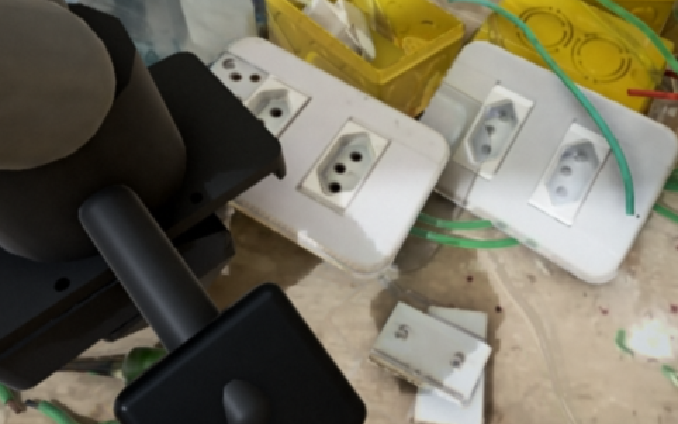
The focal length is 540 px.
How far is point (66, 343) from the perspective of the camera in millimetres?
177

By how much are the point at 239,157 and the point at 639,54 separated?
23.5 centimetres

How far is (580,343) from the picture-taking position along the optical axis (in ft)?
0.794

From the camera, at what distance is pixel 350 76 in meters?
0.285

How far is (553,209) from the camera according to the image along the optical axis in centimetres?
25.5

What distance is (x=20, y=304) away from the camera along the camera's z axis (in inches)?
6.39

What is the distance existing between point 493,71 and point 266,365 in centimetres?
19.7

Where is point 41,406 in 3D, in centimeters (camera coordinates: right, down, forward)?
(-11.3, 7.2, 24.9)

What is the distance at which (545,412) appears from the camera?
231 mm

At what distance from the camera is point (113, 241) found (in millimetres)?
143

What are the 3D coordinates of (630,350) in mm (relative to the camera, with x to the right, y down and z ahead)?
(131, 60, 238)

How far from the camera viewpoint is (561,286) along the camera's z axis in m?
0.255

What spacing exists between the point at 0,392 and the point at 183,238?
12.4 cm

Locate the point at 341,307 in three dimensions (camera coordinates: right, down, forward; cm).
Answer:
(0.4, 4.1, 26.1)

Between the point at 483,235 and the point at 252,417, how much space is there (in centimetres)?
17.0

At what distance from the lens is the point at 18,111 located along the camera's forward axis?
0.112m
